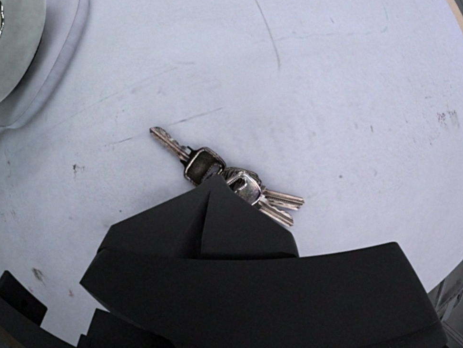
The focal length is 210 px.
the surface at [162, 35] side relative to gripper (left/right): left
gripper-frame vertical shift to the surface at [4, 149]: up by 0.021 meters
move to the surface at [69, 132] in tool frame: left by 0.117 meters / up by 0.028 meters / forward by 0.023 meters
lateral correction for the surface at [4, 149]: left
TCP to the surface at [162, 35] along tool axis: 0.051 meters
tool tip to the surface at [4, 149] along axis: 0.017 meters
